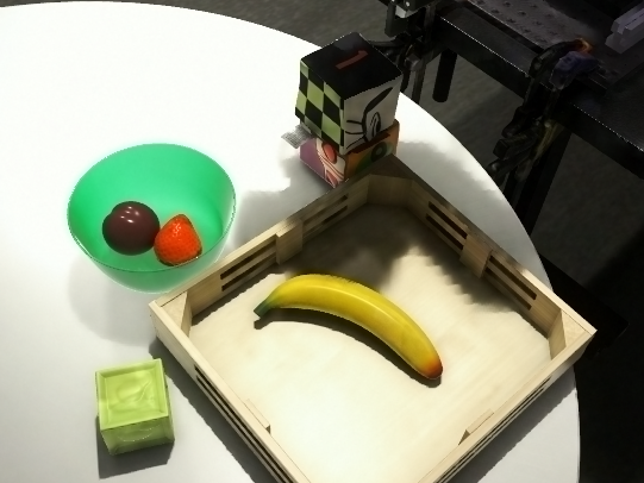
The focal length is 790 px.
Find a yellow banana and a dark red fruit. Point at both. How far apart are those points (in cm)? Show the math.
Yellow banana: at (356, 299), depth ≈ 73.8 cm
Dark red fruit: at (123, 232), depth ≈ 74.5 cm
Offset in the image plane ≈ 22.9 cm
Depth offset = 74.5 - 73.8 = 0.7 cm
Total distance = √(offset in the image plane² + depth offset²) = √(22.9² + 0.7²) = 22.9 cm
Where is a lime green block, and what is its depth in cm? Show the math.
Pixel: (147, 418)
Opposite edges: (125, 365), (141, 448)
Size in the image = √((141 - 125)² + (448 - 365)²) = 85 px
True size ≈ 7.4 cm
Depth = focal length × true size / size in the image = 790 × 7.4 / 85 = 68.8 cm
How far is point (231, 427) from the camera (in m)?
0.695
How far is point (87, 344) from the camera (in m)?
0.730
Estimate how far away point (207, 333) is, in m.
0.742
